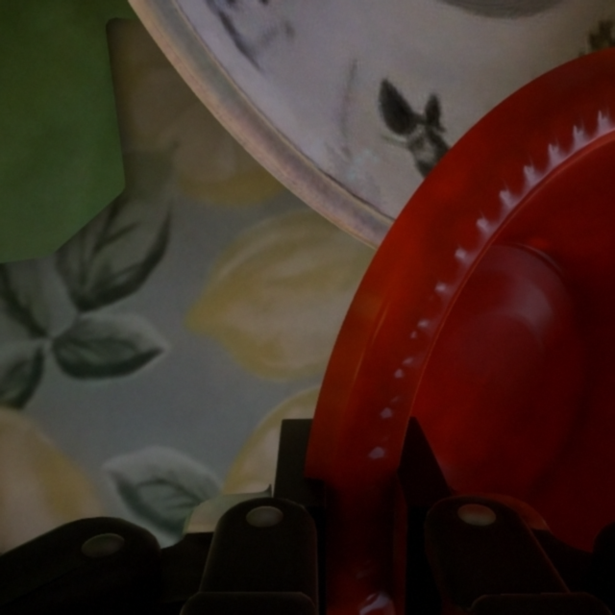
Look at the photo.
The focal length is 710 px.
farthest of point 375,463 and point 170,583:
point 375,463
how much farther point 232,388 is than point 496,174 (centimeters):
14
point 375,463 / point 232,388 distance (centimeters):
15
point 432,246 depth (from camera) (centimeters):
10
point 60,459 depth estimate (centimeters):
22
